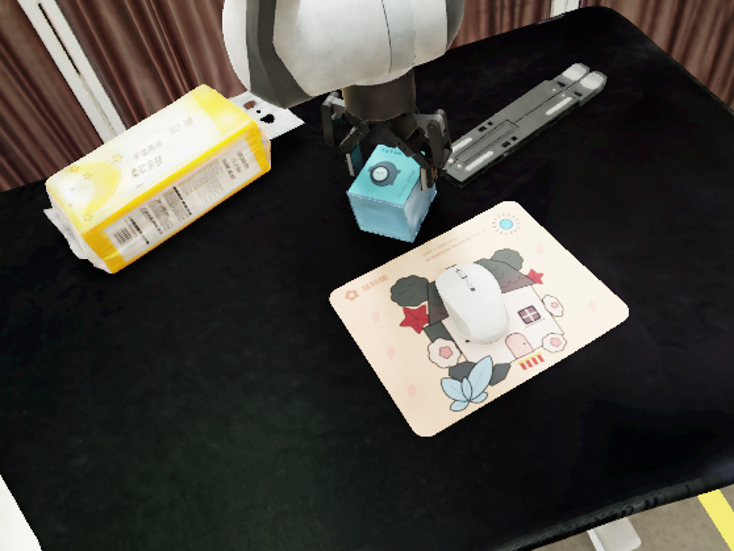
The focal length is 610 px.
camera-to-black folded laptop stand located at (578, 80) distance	853 millimetres.
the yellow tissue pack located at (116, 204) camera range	726 millimetres.
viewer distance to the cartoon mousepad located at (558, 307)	651 millimetres.
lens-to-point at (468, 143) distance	805 millimetres.
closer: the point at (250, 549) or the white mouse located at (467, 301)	The point at (250, 549).
